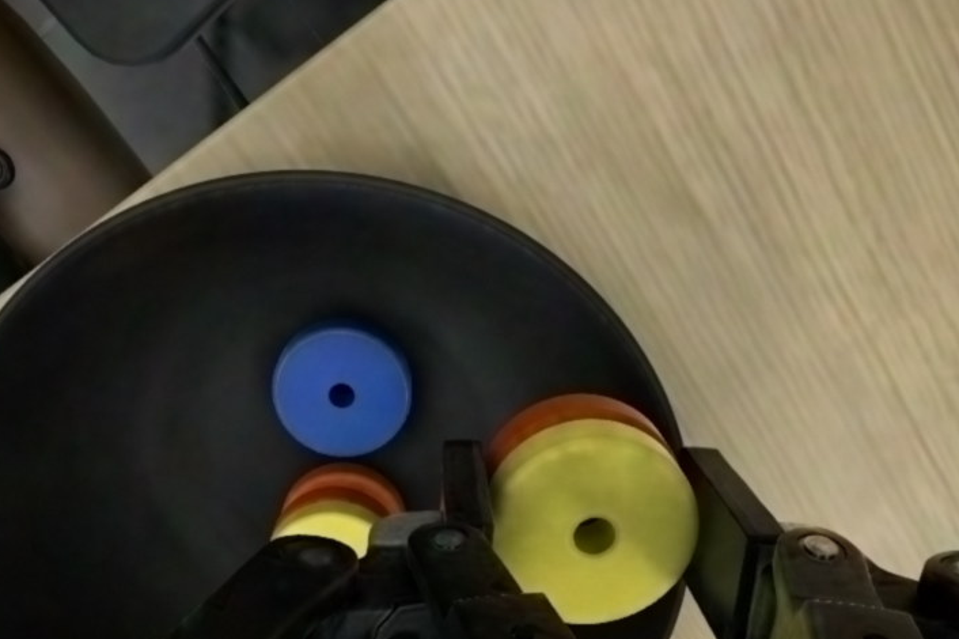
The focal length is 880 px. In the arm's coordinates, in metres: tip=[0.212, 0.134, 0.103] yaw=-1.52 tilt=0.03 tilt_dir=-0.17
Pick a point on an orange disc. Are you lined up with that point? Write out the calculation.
Orange disc: at (353, 480)
Spot straight below the gripper: (523, 373)
Offset right in the image ≈ -0.047 m
Offset up in the image ≈ -0.032 m
Image right, in the arm's axes = (cos(yaw), sin(yaw)) = (cos(-1.52), sin(-1.52)) = (0.051, -0.999)
Image up, in the arm's axes = (-sin(yaw), cos(yaw)) = (0.999, 0.051)
Move = offset right * image right + offset up * image up = -0.047 * (0.051, -0.999) + (-0.032) * (0.999, 0.051) = (-0.034, 0.045) m
Goal = tip + move = (0.212, 0.134) + (-0.034, 0.045) = (0.178, 0.179) m
Distance to move = sqrt((-0.034)^2 + 0.045^2) = 0.056 m
Lined up (within 0.02 m)? 0.056 >= 0.02, so no
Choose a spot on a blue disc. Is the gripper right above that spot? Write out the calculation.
Blue disc: at (351, 340)
Spot straight below the gripper: (523, 373)
Offset right in the image ≈ -0.047 m
Offset up in the image ≈ 0.009 m
Image right, in the arm's axes = (cos(yaw), sin(yaw)) = (cos(-1.52), sin(-1.52)) = (0.051, -0.999)
Image up, in the arm's axes = (-sin(yaw), cos(yaw)) = (0.999, 0.051)
Move = offset right * image right + offset up * image up = -0.047 * (0.051, -0.999) + 0.009 * (0.999, 0.051) = (0.007, 0.047) m
Goal = tip + move = (0.212, 0.134) + (0.007, 0.047) = (0.219, 0.181) m
Distance to move = sqrt(0.007^2 + 0.047^2) = 0.048 m
Lined up (within 0.02 m)? 0.048 >= 0.02, so no
